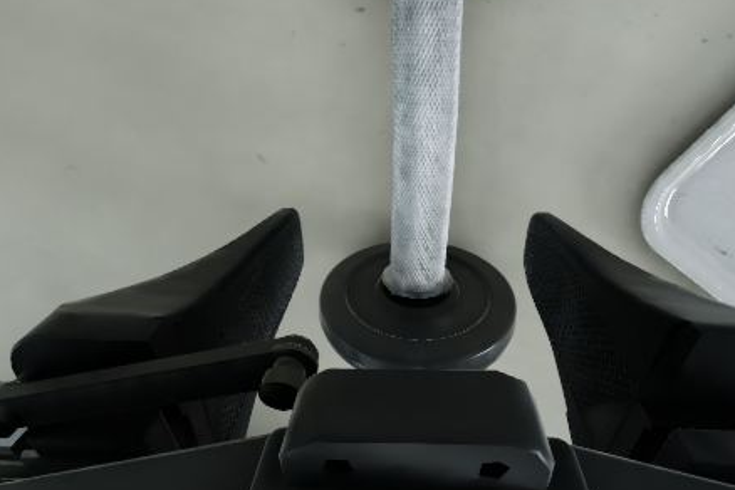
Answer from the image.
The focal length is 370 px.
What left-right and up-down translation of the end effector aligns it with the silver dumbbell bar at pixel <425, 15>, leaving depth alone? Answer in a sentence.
Correction is 0.3 centimetres right and 6.6 centimetres up.
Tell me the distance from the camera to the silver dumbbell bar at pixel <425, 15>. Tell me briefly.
Depth: 12.3 centimetres.
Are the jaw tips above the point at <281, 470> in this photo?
Yes.
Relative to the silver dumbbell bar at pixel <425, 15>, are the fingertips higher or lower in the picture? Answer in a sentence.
In the picture, the fingertips appear lower than the silver dumbbell bar at pixel <425, 15>.
